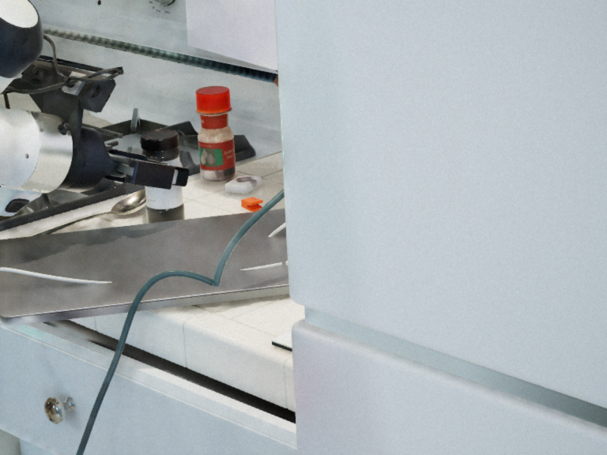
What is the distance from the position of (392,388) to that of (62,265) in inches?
30.15

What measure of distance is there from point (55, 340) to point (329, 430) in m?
0.687

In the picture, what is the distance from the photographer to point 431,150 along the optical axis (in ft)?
4.354

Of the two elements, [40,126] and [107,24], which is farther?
[107,24]

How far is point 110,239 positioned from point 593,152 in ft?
3.417

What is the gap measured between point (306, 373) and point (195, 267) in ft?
1.987

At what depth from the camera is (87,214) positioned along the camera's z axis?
2.336 meters

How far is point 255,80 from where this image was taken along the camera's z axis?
265.0 cm

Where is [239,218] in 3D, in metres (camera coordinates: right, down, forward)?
(-0.073, -0.010, 2.225)

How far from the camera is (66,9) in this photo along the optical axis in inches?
111.61

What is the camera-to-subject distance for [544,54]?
1.230 meters

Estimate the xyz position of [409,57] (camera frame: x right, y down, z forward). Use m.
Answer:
(0.072, -0.117, 1.320)

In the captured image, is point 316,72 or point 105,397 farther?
point 105,397

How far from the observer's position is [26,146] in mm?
2076

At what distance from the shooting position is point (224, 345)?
1.929 meters

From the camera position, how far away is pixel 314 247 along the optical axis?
144.3 centimetres

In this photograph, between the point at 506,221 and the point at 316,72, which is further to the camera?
the point at 316,72
